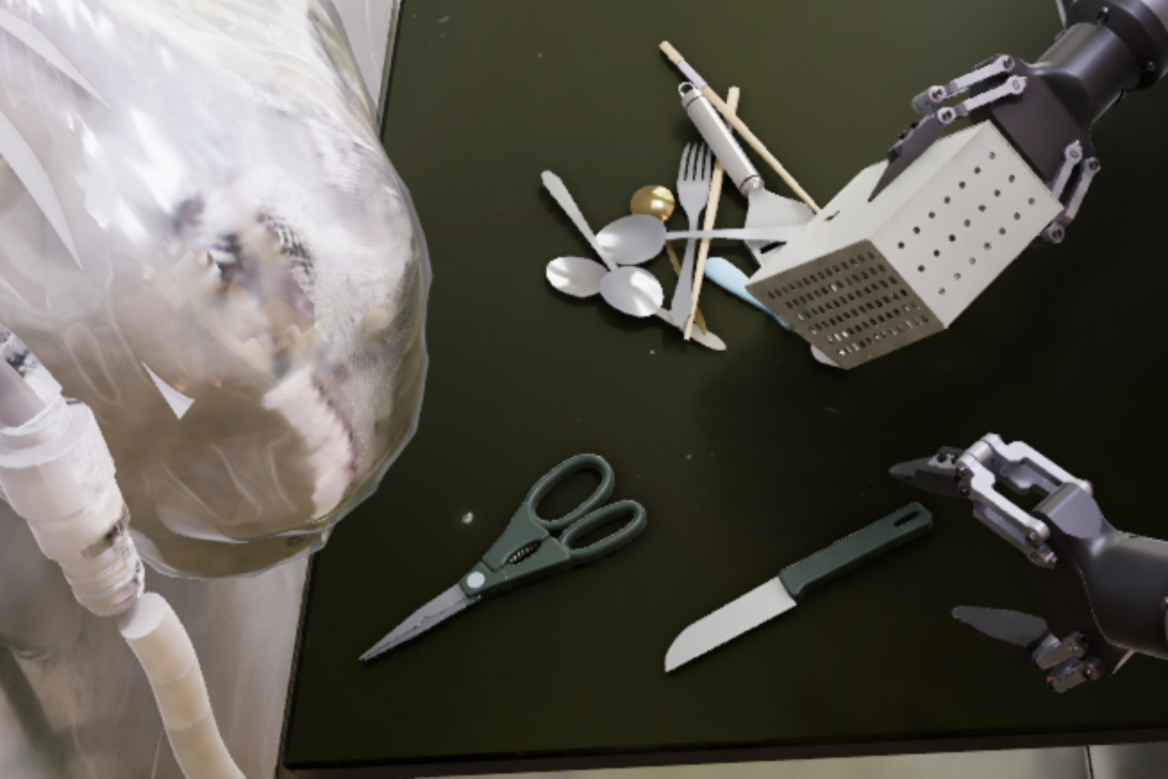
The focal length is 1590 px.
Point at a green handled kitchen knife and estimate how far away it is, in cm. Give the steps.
Location: (895, 533)
Edge pixels: (666, 656), (926, 510)
Apparent span = sqrt((926 - 666)^2 + (656 - 510)^2) = 298 px
Physical span: about 17.6 cm
Distance = focal length * physical span / apparent span = 1590 * 17.6 / 298 = 93.9 cm
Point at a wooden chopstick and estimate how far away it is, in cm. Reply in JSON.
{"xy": [690, 74], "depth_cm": 118.9}
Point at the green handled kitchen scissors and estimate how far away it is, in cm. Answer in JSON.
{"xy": [488, 577], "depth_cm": 95.8}
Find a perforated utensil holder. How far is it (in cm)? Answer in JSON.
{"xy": [972, 245], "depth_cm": 82.1}
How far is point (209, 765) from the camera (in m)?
0.628
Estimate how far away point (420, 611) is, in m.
0.956
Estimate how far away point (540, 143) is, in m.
1.188
